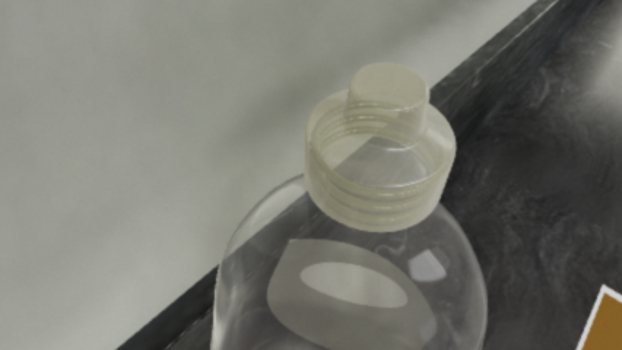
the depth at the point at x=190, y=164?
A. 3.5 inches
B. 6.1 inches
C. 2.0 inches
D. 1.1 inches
B

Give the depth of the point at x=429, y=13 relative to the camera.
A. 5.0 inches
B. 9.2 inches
B

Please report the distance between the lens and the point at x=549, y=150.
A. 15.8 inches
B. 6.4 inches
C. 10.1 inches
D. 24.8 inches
A

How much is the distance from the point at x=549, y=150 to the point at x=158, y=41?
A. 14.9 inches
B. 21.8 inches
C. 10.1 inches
A

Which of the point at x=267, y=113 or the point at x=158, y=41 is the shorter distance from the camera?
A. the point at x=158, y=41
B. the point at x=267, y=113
A

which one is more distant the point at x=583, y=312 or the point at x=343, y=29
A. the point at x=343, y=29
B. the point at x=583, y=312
B

